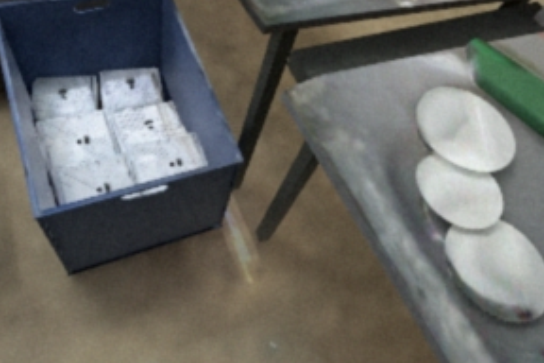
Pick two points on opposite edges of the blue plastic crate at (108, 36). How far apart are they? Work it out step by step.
Physical size ≈ 47.0 cm
Edges: (18, 142), (217, 100)
Size in the image = √((217 - 18)² + (142 - 100)²) = 203 px
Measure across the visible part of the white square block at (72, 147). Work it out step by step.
Physical size ≈ 19.6 cm
Edges: (43, 154), (115, 138)
Size in the image = √((115 - 43)² + (154 - 138)²) = 74 px
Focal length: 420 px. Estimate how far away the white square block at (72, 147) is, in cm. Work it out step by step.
Distance = focal length · physical size / size in the image = 420 · 19.6 / 74 = 111.2 cm
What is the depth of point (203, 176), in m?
0.961
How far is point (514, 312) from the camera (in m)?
0.517
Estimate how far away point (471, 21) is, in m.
0.918
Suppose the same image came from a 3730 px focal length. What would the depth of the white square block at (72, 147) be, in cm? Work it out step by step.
Distance = focal length · physical size / size in the image = 3730 · 19.6 / 74 = 987.9 cm
